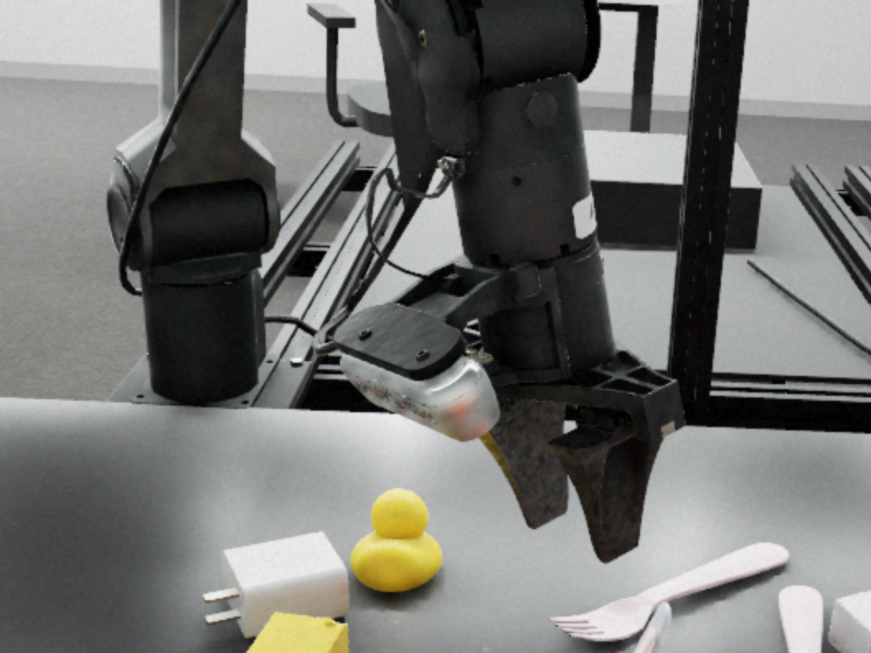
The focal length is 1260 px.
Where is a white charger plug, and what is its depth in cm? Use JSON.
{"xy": [294, 579], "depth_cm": 59.8}
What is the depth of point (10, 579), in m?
0.637
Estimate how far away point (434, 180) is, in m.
1.587
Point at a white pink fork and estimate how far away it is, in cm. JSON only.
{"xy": [629, 610], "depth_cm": 63.1}
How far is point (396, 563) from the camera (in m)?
0.635
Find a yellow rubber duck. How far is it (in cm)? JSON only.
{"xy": [395, 558], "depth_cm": 63.5}
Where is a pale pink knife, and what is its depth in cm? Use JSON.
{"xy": [807, 640], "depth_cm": 61.4}
